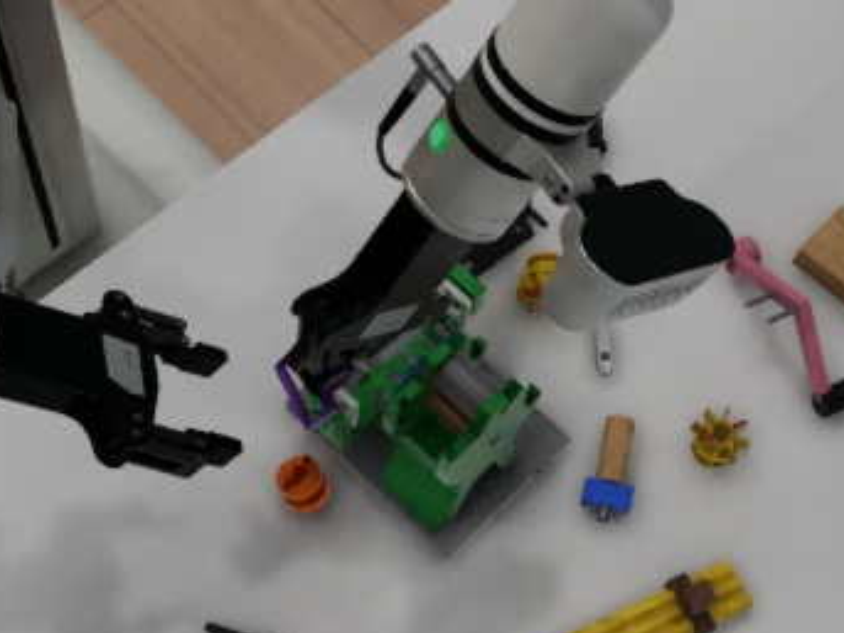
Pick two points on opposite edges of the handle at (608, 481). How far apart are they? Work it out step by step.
Physical size ≈ 6.7 cm
Edge pixels: (602, 521), (620, 416)
Size in pixels = √((620 - 602)² + (521 - 416)²) = 107 px
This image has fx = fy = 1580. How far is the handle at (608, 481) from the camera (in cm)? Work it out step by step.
Distance = focal length · physical size / size in pixels = 1580 · 6.7 / 107 = 98.9 cm
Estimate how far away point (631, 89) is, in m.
1.106
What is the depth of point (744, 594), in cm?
95.3
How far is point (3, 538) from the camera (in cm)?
96.3
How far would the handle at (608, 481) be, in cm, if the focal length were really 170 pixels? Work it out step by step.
Distance = focal length · physical size / size in pixels = 170 · 6.7 / 107 = 10.6 cm
